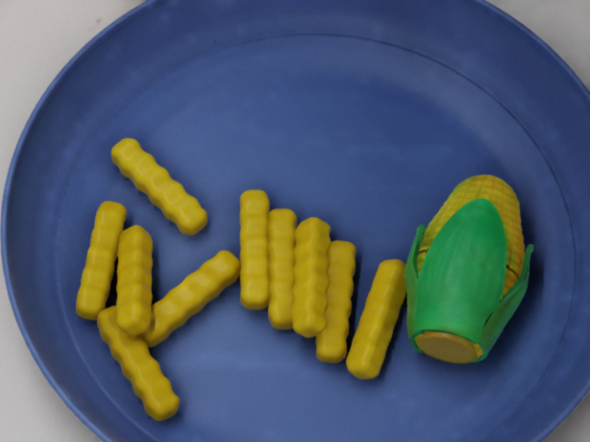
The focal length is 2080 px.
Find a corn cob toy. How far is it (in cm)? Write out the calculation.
Position in the image: (483, 261)
Opposite edges: (441, 360), (496, 176)
Size in pixels = sqrt((496 - 441)**2 + (360 - 176)**2) = 192 px
Real size ~ 7.7 cm
Depth = focal length * real size / size in pixels = 2080 * 7.7 / 192 = 83.4 cm
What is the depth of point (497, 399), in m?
0.812
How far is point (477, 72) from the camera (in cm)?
87.5
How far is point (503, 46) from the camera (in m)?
0.865
